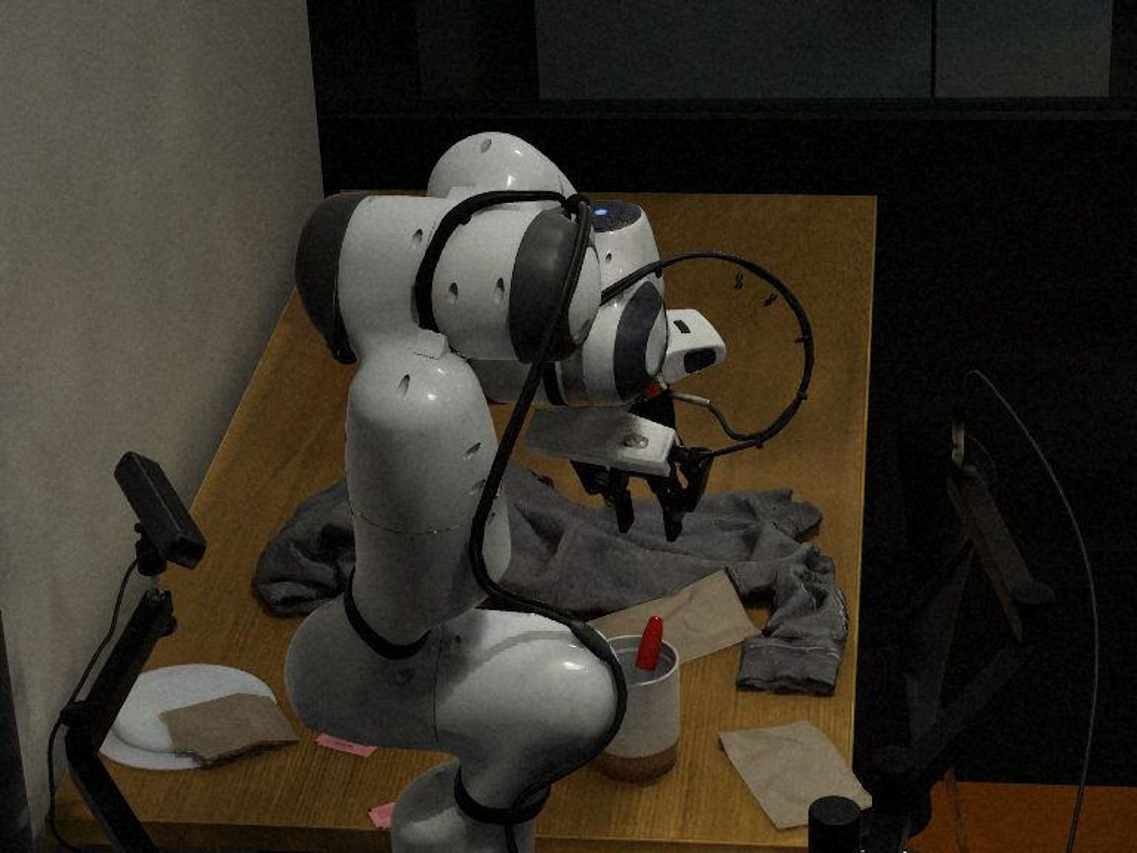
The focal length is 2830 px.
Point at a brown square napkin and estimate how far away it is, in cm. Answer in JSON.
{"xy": [205, 733], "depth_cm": 276.1}
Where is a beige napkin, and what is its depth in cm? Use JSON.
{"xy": [792, 781], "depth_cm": 267.6}
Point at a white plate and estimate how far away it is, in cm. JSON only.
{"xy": [147, 730], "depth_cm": 277.3}
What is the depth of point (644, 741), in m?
2.658
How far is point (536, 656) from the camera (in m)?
2.067
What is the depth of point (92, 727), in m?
2.411
